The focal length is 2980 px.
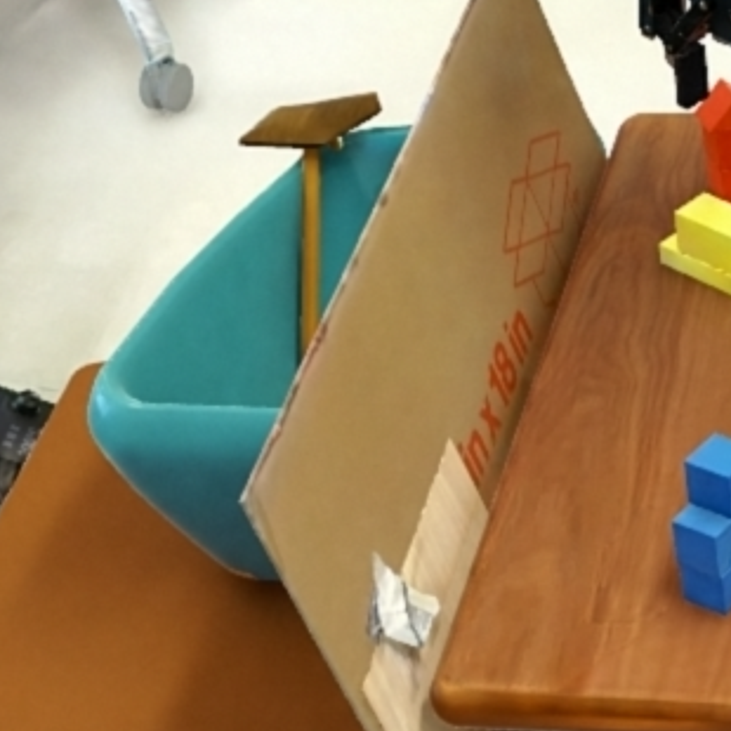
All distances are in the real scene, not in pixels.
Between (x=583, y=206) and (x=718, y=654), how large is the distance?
0.493 metres

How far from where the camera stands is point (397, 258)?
5.658 feet

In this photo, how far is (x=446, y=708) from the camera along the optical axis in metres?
1.602

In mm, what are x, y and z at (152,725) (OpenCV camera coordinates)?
(-131, 221, 1830)

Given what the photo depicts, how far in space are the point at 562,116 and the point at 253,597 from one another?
1.262 ft

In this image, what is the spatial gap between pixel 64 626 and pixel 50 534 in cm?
10.0

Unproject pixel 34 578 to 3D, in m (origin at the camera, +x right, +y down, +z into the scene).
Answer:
(-0.218, 0.140, 1.967)

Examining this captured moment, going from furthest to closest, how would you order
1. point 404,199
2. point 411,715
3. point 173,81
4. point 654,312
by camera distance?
point 173,81
point 654,312
point 404,199
point 411,715

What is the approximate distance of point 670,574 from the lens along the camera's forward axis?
5.416ft

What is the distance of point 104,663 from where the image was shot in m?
1.885

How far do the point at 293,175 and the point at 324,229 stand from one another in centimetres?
5.6

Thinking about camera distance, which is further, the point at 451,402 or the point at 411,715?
the point at 451,402

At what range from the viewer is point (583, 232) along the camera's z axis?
77.17 inches

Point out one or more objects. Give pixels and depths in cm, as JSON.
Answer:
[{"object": "cardboard backdrop", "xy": [444, 253], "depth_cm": 178.7}]

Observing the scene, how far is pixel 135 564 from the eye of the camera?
6.438 ft

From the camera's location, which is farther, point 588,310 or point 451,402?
point 588,310

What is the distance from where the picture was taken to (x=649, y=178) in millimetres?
1987

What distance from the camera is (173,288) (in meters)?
1.927
